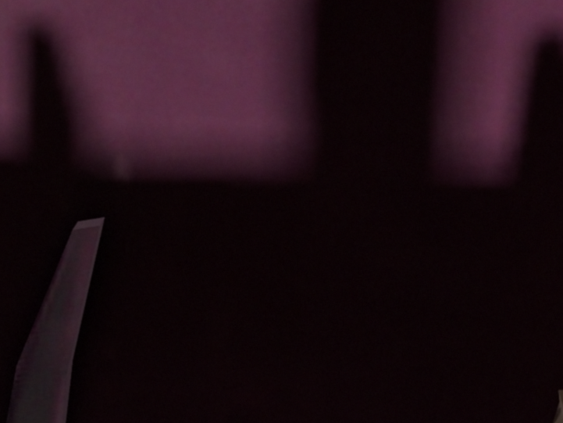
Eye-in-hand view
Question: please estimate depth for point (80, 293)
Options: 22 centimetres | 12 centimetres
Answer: 22 centimetres

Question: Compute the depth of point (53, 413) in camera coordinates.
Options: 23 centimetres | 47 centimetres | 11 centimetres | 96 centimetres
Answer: 23 centimetres

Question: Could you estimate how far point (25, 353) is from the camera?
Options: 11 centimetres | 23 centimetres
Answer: 23 centimetres

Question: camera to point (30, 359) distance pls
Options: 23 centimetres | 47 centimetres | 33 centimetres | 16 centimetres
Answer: 23 centimetres

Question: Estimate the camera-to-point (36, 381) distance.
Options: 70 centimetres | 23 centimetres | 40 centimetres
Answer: 23 centimetres

